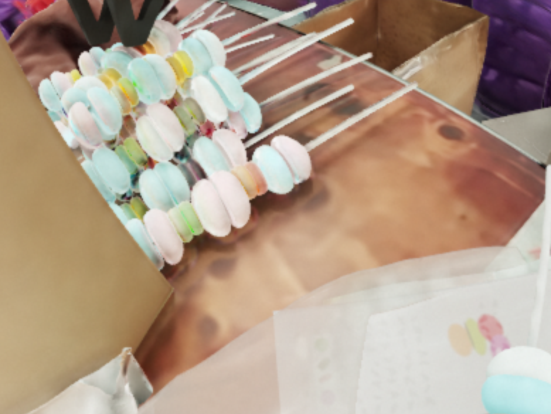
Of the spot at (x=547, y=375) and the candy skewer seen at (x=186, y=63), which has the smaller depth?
spot at (x=547, y=375)
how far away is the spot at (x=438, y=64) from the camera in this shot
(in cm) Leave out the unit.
62
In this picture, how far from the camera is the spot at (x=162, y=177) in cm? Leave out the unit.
19
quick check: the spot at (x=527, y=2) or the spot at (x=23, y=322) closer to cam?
spot at (x=23, y=322)
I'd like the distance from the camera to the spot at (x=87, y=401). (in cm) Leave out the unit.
11
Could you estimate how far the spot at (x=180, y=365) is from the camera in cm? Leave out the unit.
15
